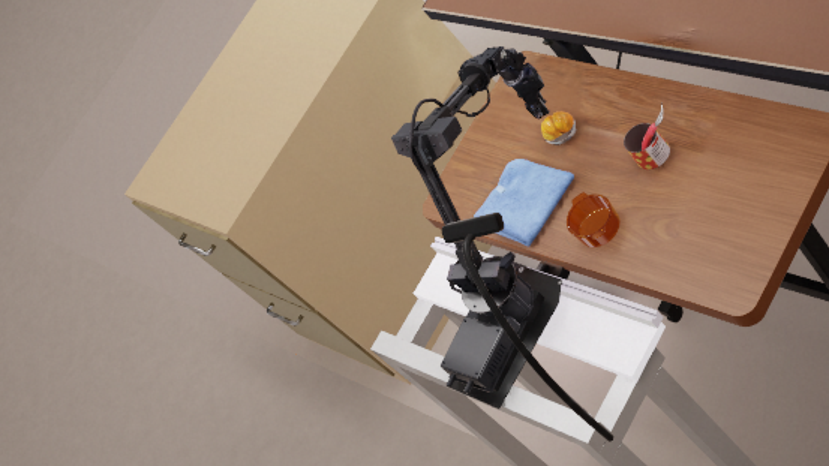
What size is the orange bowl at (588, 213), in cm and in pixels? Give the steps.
True size ≈ 9.9 cm
Opposite edges: (572, 199), (611, 238)
Size in pixels = √((611 − 572)² + (238 − 199)²) = 55 px
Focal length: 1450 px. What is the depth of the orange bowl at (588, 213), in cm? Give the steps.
Distance from the camera = focal length × true size ÷ size in pixels = 1450 × 9.9 ÷ 55 = 261.0 cm
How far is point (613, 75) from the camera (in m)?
2.680
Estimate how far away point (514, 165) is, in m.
2.652
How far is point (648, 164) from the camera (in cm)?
248.9
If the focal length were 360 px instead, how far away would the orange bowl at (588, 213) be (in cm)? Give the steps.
Distance from the camera = focal length × true size ÷ size in pixels = 360 × 9.9 ÷ 55 = 64.8 cm
